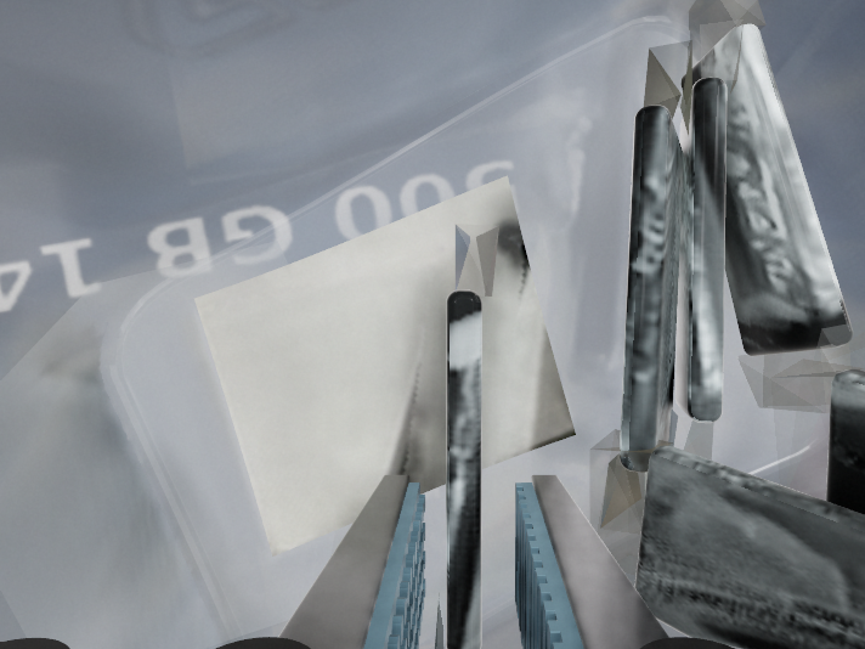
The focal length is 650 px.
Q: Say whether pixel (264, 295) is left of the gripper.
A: Yes.
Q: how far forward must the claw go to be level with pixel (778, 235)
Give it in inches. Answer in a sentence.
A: The approach depth from the fingertips to pixel (778, 235) is about 0.8 inches.
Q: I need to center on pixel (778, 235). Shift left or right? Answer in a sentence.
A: To center on pixel (778, 235), the arm must translate right.
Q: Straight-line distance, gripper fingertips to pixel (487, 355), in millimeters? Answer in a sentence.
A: Pixel (487, 355) is located 44 millimeters from the end effector's fingertips.
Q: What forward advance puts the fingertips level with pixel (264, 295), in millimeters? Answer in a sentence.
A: Along the tool axis, pixel (264, 295) sits beyond the tool tip by 28 millimeters.
